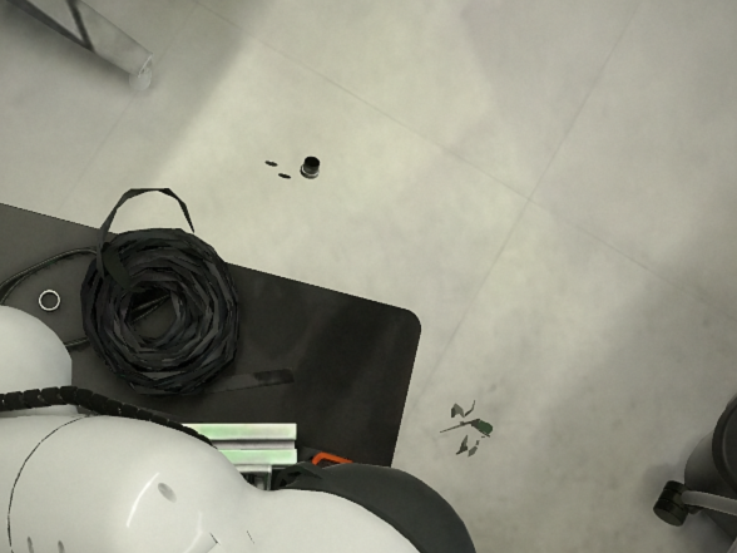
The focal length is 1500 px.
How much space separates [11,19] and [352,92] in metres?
0.535

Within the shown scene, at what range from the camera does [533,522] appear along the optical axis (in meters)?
2.220

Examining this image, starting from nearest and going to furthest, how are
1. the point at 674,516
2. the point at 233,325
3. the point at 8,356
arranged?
the point at 8,356 → the point at 233,325 → the point at 674,516

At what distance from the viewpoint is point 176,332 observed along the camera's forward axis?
1403 mm

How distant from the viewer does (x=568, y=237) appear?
7.675 feet

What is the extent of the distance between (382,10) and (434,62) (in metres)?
0.117

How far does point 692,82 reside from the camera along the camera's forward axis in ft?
8.009

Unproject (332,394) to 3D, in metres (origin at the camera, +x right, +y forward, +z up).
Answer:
(-0.034, 1.444, -0.114)

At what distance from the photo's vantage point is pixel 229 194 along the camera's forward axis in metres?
2.267

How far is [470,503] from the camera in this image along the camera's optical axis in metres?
2.211

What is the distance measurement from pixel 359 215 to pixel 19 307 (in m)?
0.940

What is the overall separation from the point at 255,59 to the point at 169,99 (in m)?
0.149

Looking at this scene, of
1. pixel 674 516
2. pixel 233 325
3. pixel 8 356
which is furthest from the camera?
pixel 674 516

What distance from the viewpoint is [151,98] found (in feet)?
7.494

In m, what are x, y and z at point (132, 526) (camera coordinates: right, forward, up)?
(-0.117, 0.739, -0.123)

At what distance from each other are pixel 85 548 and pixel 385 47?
1.701 m

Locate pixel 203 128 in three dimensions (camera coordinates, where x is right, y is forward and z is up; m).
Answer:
(-0.252, 2.286, 0.227)

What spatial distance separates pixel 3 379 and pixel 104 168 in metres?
1.344

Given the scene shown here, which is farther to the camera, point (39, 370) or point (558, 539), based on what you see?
point (558, 539)

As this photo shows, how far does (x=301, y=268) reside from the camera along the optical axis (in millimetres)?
2257

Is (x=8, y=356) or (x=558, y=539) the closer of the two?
(x=8, y=356)

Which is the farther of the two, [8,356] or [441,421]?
[441,421]

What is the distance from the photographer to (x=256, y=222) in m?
2.263
